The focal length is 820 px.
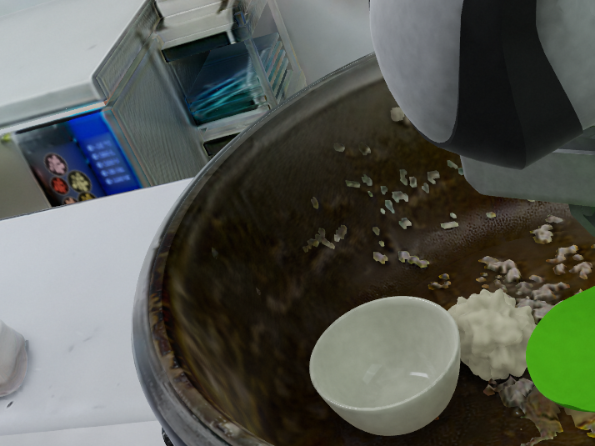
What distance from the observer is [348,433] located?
0.614 meters

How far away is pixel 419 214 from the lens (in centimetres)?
74.6

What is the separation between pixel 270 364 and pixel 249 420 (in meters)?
0.083

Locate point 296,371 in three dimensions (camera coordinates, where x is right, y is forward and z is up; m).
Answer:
(-0.001, 0.659, -0.118)

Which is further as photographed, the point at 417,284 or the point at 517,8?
the point at 417,284

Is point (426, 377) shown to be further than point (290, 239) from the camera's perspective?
No

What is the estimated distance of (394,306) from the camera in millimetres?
627

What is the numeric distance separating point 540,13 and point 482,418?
0.405m

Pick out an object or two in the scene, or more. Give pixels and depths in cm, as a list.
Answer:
- small white container (372, 375): 63.6 cm

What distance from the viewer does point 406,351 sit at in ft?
2.087

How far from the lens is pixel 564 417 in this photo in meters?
0.560

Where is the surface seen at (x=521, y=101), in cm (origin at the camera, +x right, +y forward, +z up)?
(7.0, 25.5, 3.8)

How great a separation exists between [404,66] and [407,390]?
1.274ft

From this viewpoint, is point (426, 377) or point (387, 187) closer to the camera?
point (426, 377)

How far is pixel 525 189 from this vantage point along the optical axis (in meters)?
0.487

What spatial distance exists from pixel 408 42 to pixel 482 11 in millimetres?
40

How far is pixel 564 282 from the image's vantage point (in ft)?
2.172

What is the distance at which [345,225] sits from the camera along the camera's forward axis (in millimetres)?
715
